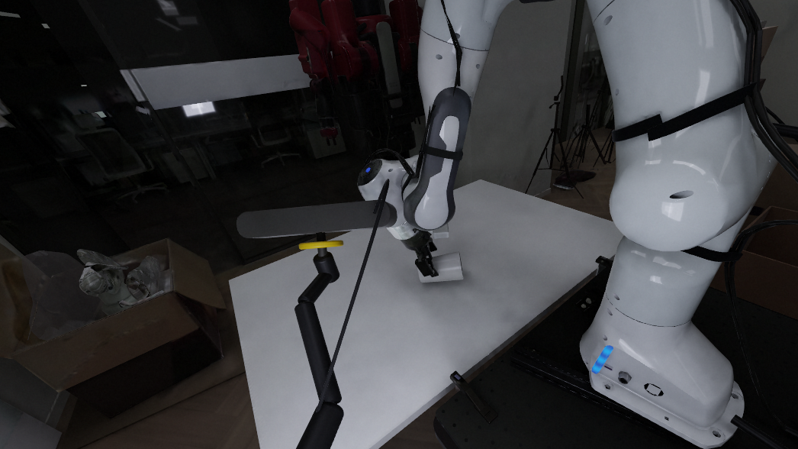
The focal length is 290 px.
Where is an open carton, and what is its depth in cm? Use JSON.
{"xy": [109, 343], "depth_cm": 127.7}
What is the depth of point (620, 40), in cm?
28.5
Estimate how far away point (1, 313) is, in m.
1.179
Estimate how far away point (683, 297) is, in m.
0.358
